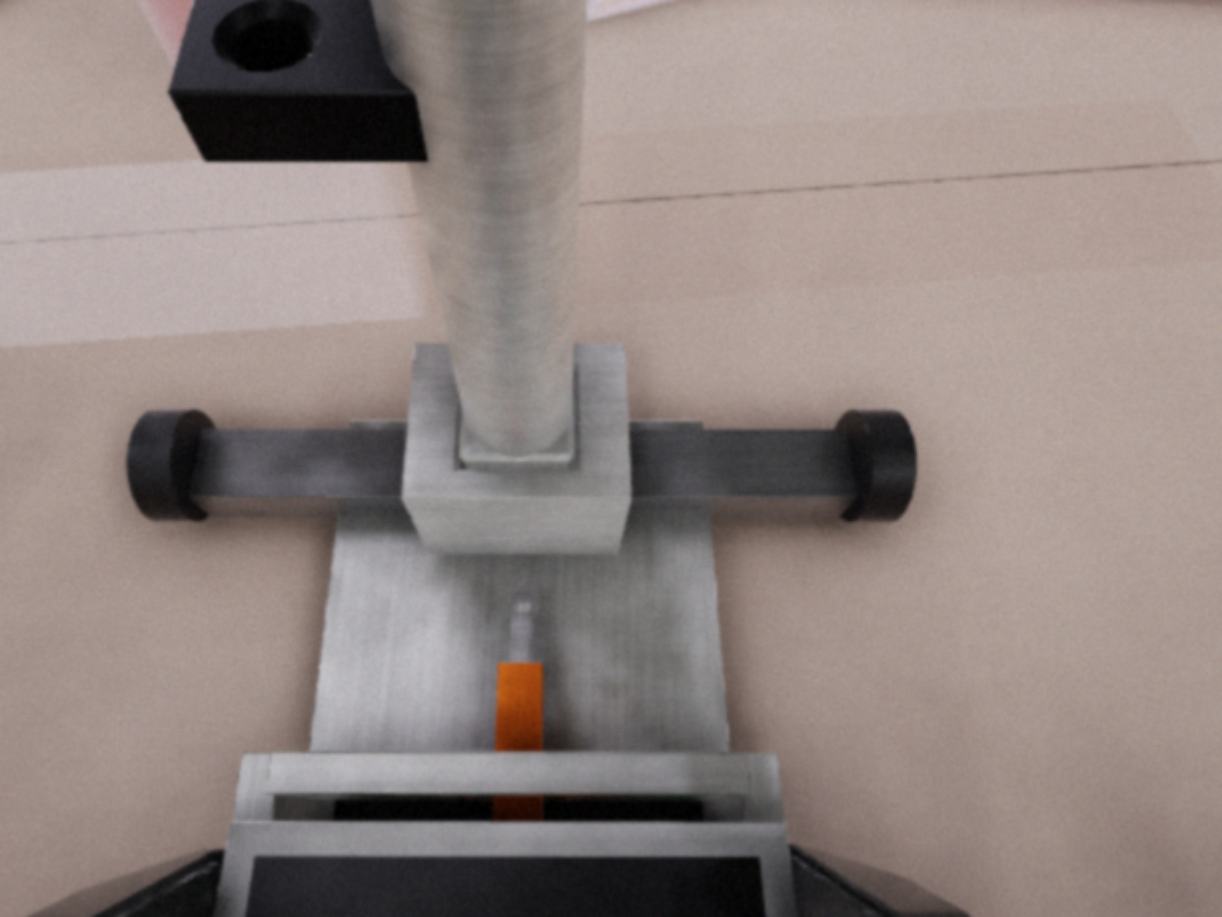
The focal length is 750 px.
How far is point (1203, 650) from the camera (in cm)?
15.8
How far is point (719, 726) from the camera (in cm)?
14.4
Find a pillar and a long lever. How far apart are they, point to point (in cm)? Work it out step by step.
Pillar: pixel (502, 34), depth ≈ 6.0 cm
Long lever: pixel (524, 724), depth ≈ 12.8 cm
Gap in the image plane ≈ 7.5 cm
Depth gap = 12.8 − 6.0 = 6.8 cm
Distance = √(gap in the image plane² + depth gap²) = √(7.5² + 6.8²) = 10.1 cm
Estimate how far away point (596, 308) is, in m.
0.192
